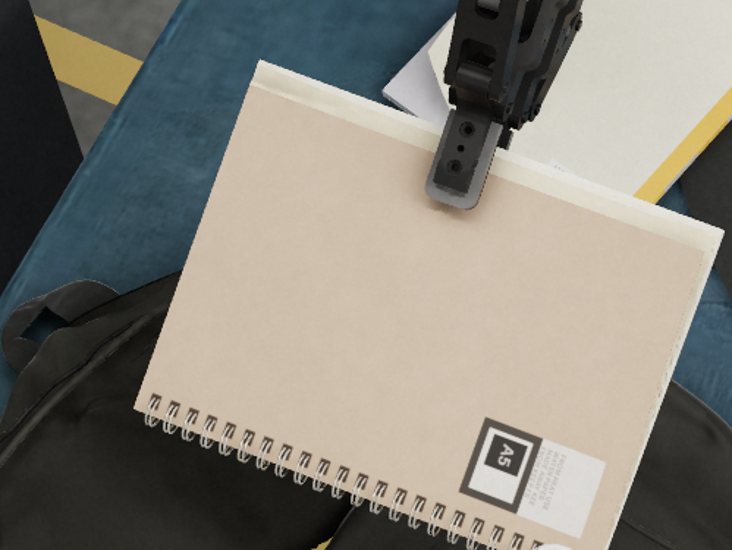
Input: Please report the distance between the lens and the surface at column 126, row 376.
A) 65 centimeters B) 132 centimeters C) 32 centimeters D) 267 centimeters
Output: B
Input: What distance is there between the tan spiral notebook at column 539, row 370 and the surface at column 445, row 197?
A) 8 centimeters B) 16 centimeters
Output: A
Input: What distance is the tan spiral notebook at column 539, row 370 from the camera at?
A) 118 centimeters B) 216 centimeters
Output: A
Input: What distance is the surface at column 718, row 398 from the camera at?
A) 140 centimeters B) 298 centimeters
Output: A
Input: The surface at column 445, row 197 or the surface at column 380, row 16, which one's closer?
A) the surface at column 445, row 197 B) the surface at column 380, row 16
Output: A
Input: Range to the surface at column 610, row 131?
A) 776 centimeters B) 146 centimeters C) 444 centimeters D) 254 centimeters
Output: B
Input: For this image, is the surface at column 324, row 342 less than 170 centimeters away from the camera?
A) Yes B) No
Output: A
